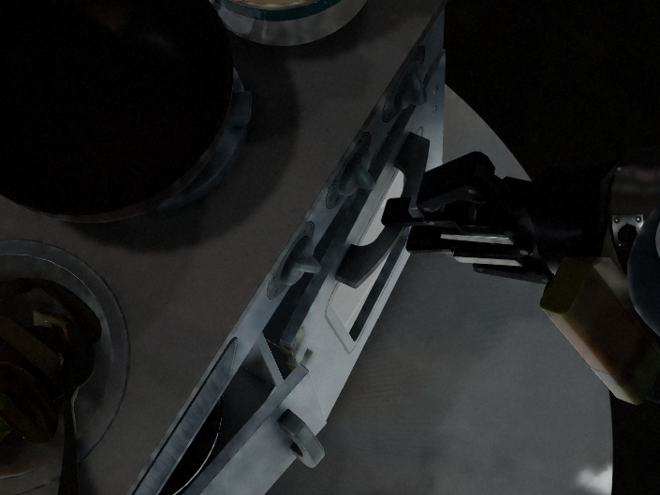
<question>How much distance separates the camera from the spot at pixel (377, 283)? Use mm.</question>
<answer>approximately 1132 millimeters</answer>
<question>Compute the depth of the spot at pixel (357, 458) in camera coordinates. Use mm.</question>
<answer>approximately 1200 millimeters</answer>
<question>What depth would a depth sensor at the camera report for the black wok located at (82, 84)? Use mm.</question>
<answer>approximately 811 millimeters</answer>
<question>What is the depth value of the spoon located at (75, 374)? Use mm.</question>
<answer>approximately 802 millimeters</answer>
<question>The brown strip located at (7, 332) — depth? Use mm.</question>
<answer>approximately 811 millimeters</answer>
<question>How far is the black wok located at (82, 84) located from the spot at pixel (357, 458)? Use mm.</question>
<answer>approximately 527 millimeters</answer>
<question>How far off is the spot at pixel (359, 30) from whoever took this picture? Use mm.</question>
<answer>approximately 844 millimeters</answer>
